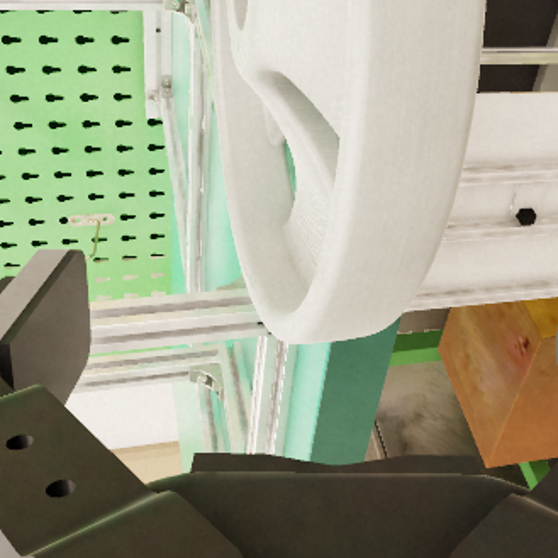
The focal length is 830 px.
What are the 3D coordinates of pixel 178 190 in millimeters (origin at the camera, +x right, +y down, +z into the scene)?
(-129, -118, 1107)

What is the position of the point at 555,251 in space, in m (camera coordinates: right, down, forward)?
(0.407, -0.040, 1.195)

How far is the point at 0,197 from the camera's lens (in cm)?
140.8

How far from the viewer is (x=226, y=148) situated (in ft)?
1.471

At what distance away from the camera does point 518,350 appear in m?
1.394

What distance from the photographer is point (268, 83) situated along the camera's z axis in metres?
0.324

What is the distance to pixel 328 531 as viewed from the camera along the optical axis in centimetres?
8.1

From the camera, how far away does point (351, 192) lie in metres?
0.222

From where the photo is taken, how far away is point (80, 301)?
148 millimetres

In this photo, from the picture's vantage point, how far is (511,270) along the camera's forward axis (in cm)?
120.3

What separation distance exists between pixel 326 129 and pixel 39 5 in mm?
462

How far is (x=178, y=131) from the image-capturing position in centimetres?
120.1

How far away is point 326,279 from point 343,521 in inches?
6.71

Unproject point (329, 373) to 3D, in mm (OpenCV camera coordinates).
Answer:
(27, 47, 429)

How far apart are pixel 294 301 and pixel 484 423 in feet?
4.227
